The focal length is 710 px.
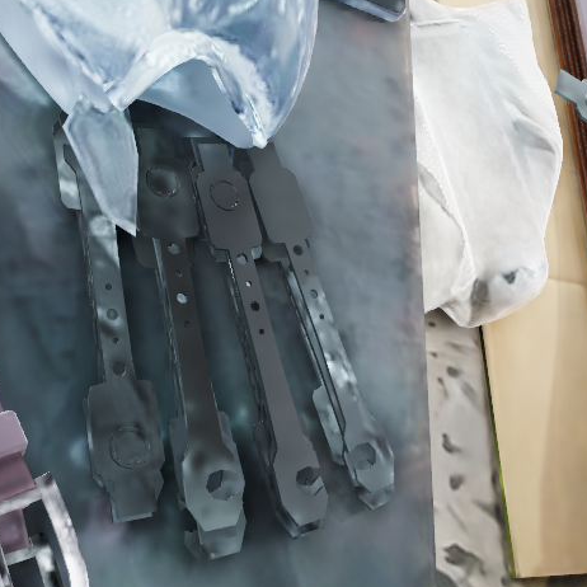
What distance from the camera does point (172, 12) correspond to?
0.271 meters

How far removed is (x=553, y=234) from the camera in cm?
56.1

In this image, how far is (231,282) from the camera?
0.327 metres

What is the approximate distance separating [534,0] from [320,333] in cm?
45.5

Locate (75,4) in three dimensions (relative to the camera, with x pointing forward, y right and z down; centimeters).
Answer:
(26.4, -8.1, -10.7)

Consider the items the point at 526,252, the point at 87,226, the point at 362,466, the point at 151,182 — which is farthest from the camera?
the point at 526,252

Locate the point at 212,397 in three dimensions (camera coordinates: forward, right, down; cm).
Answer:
(30.0, -3.4, 4.4)

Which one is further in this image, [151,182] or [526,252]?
[526,252]

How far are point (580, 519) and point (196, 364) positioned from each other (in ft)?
1.051

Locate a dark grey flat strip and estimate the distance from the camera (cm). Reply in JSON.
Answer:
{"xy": [123, 414], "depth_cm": 28.0}

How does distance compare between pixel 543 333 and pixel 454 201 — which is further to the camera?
pixel 543 333

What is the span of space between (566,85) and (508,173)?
0.102m

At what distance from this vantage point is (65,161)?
0.303 meters

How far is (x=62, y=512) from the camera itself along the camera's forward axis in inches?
8.82

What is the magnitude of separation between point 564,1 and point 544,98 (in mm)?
163

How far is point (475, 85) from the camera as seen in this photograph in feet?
1.651

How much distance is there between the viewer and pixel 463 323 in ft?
1.556

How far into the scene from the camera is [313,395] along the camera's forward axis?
1.105ft
